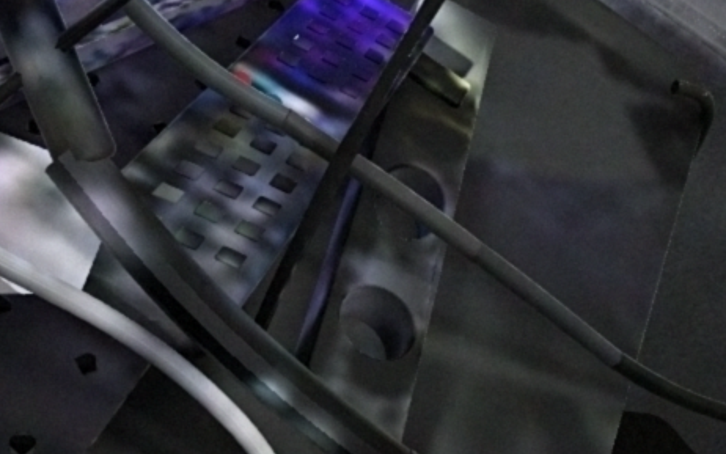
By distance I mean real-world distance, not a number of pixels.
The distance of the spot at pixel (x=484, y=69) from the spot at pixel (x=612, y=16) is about 0.13 m.
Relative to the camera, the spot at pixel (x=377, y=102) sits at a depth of 0.24 m.
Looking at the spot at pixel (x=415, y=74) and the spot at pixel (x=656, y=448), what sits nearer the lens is the spot at pixel (x=415, y=74).
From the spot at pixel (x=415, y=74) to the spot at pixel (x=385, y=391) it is 0.12 m.
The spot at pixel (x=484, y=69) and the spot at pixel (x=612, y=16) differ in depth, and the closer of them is the spot at pixel (x=484, y=69).
